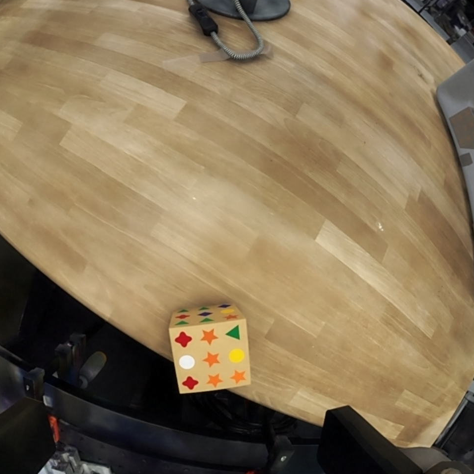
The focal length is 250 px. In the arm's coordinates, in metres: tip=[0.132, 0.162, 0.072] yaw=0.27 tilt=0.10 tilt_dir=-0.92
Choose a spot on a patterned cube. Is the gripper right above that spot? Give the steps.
Patterned cube: pixel (199, 349)
Where the gripper would land: (189, 331)
Offset right in the image ≈ 0.007 m
Offset up in the image ≈ -0.014 m
Image right, in the arm's axes = (cos(yaw), sin(yaw)) = (cos(0.27), sin(0.27)) = (0.964, 0.267)
Image up, in the arm's axes = (-sin(yaw), cos(yaw)) = (-0.267, 0.964)
Move = offset right × image right + offset up × image up = 0.007 × (0.964, 0.267) + (-0.014) × (-0.267, 0.964) = (0.010, -0.012) m
New position = tip + move = (0.132, 0.162) + (0.010, -0.012) = (0.142, 0.150) m
Distance to move = √(0.010² + (-0.012)²) = 0.016 m
Lined up (within 0.02 m)? 0.016 < 0.02, so yes
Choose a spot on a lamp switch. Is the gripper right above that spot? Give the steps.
Lamp switch: pixel (207, 22)
Where the gripper would land: (189, 331)
Offset right in the image ≈ 0.018 m
Offset up in the image ≈ 0.330 m
Image right, in the arm's axes = (cos(yaw), sin(yaw)) = (cos(0.27), sin(0.27)) = (0.964, 0.267)
Image up, in the arm's axes = (-sin(yaw), cos(yaw)) = (-0.267, 0.964)
Move = offset right × image right + offset up × image up = 0.018 × (0.964, 0.267) + 0.330 × (-0.267, 0.964) = (-0.071, 0.323) m
New position = tip + move = (0.132, 0.162) + (-0.071, 0.323) = (0.061, 0.485) m
Distance to move = √((-0.071)² + 0.323²) = 0.331 m
Lined up (within 0.02 m)? 0.331 ≥ 0.02, so no
